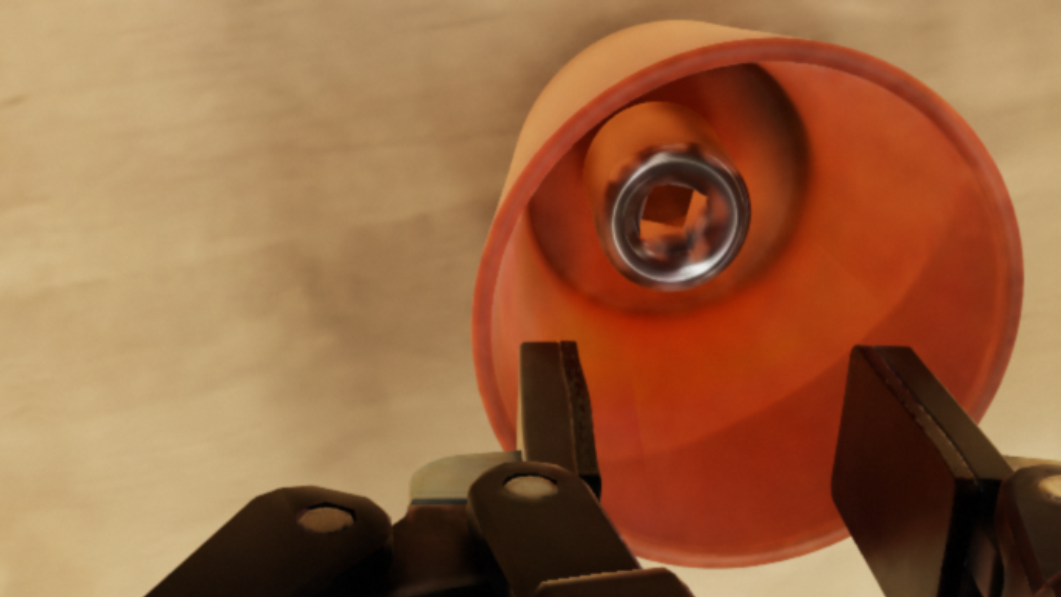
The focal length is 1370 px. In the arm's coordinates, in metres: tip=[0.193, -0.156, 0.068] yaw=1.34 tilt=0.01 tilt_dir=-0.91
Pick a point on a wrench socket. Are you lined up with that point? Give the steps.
Wrench socket: at (677, 258)
Spot straight below the gripper: (635, 226)
Error right in the image ≈ 0.008 m
Error up in the image ≈ -0.006 m
Image right, in the arm's axes = (cos(yaw), sin(yaw)) = (cos(1.34), sin(1.34)) = (0.229, 0.973)
Image up, in the arm's axes = (-sin(yaw), cos(yaw)) = (-0.973, 0.229)
Move = error right × image right + error up × image up = 0.008 × (0.229, 0.973) + (-0.006) × (-0.973, 0.229) = (0.008, 0.006) m
New position = tip + move = (0.193, -0.156) + (0.008, 0.006) = (0.201, -0.150) m
Distance to move = √(0.008² + 0.006²) = 0.010 m
Lined up (within 0.02 m)? 0.010 < 0.02, so yes
